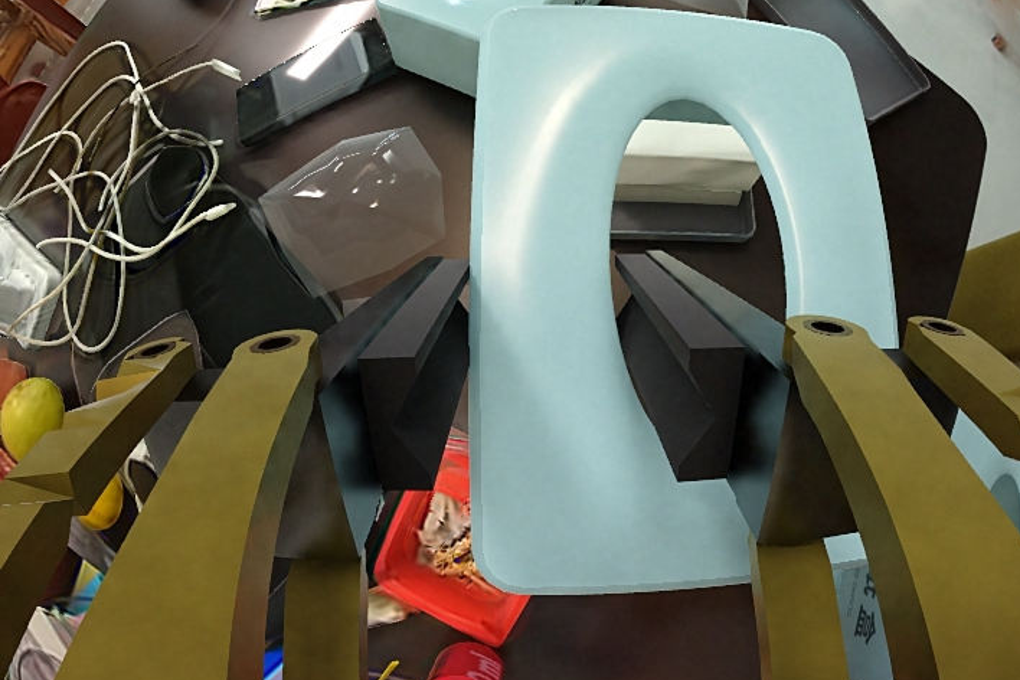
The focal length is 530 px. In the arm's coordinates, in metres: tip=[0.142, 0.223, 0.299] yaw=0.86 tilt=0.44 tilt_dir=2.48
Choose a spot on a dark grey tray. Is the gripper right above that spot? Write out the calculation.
Dark grey tray: at (686, 222)
Going straight down, the gripper lands at: (550, 356)
Gap right in the image ≈ 0.093 m
Gap up in the image ≈ 0.088 m
Image right, in the arm's axes = (cos(yaw), sin(yaw)) = (cos(0.86), sin(0.86)) = (0.652, 0.758)
Image up, in the arm's axes = (-sin(yaw), cos(yaw)) = (-0.758, 0.652)
Move = gap right × image right + gap up × image up = 0.093 × (0.652, 0.758) + 0.088 × (-0.758, 0.652) = (-0.006, 0.128) m
Target = tip + move = (0.142, 0.223) + (-0.006, 0.128) = (0.136, 0.351) m
Length of the move = √((-0.006)² + 0.128²) = 0.128 m
Lined up (within 0.02 m)? 0.128 ≥ 0.02, so no
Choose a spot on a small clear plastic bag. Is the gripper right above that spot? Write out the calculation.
Small clear plastic bag: at (311, 219)
Going straight down, the gripper lands at: (550, 356)
Gap right in the image ≈ -0.154 m
Gap up in the image ≈ 0.093 m
Image right, in the arm's axes = (cos(yaw), sin(yaw)) = (cos(0.86), sin(0.86)) = (0.652, 0.758)
Image up, in the arm's axes = (-sin(yaw), cos(yaw)) = (-0.758, 0.652)
Move = gap right × image right + gap up × image up = -0.154 × (0.652, 0.758) + 0.093 × (-0.758, 0.652) = (-0.171, -0.056) m
Target = tip + move = (0.142, 0.223) + (-0.171, -0.056) = (-0.029, 0.167) m
Length of the move = √((-0.171)² + (-0.056)²) = 0.180 m
Lined up (within 0.02 m)? 0.180 ≥ 0.02, so no
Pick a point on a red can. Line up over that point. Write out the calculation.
Red can: at (477, 657)
Going straight down, the gripper lands at: (550, 356)
Gap right in the image ≈ -0.052 m
Gap up in the image ≈ -0.194 m
Image right, in the arm's axes = (cos(yaw), sin(yaw)) = (cos(0.86), sin(0.86)) = (0.652, 0.758)
Image up, in the arm's axes = (-sin(yaw), cos(yaw)) = (-0.758, 0.652)
Move = gap right × image right + gap up × image up = -0.052 × (0.652, 0.758) + (-0.194) × (-0.758, 0.652) = (0.113, -0.166) m
Target = tip + move = (0.142, 0.223) + (0.113, -0.166) = (0.255, 0.057) m
Length of the move = √(0.113² + (-0.166)²) = 0.201 m
Already lined up (within 0.02 m)? 0.201 ≥ 0.02, so no
